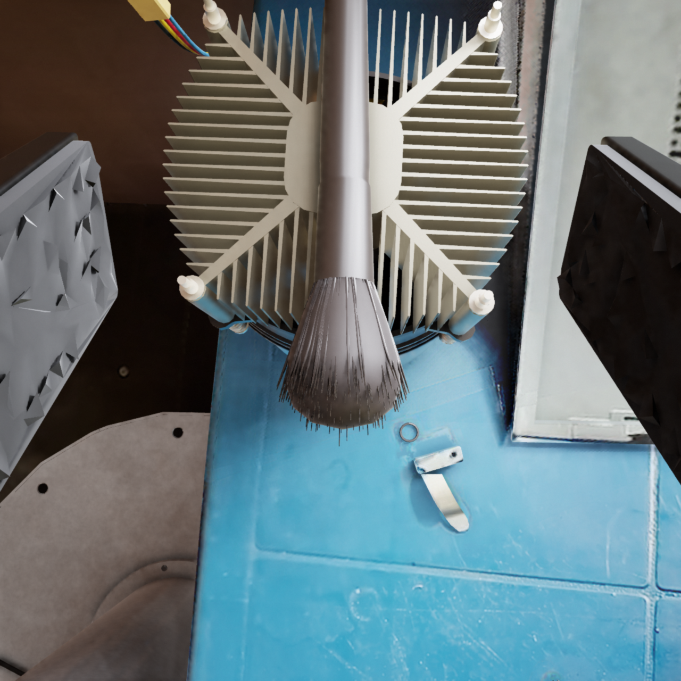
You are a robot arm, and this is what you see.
Prompt: I want to know how far the point at x=81, y=440 is from the camera. Report lengths in centimeters. Use a full sentence.
Response: The point at x=81, y=440 has a depth from the camera of 73.2 centimeters.

Prompt: Camera-to-brush at x=357, y=373 range (centimeters)? Use a full sentence.
Response: The brush at x=357, y=373 lies at roughly 14.0 centimeters from the camera.

Prompt: Depth to the small silver metal clip at x=460, y=521, please. Report lengths in centimeters. Use a full sentence.
Response: The camera is separated from the small silver metal clip at x=460, y=521 by 29.4 centimeters.

